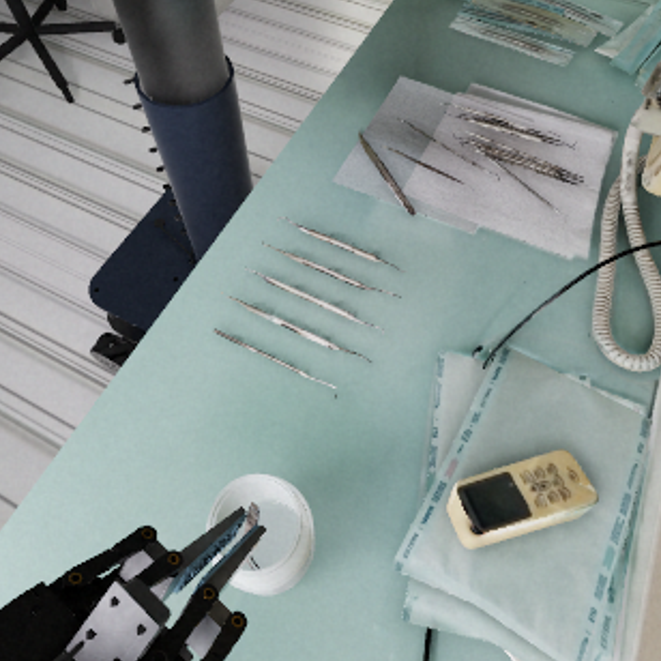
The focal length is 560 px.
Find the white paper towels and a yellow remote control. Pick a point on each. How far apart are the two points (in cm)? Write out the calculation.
White paper towels: at (535, 224), depth ~ 66.7 cm
Yellow remote control: at (522, 501), depth ~ 45.5 cm
Difference in the image plane ~ 26.1 cm
Depth difference = 66.7 - 45.5 = 21.2 cm
Total distance = sqrt(difference in the image plane**2 + depth difference**2) = sqrt(26.1**2 + 21.2**2) = 33.6 cm
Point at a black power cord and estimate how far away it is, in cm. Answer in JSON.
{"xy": [426, 659], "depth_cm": 44.1}
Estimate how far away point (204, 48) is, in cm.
79.4
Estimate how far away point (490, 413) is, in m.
0.525
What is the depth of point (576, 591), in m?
0.437
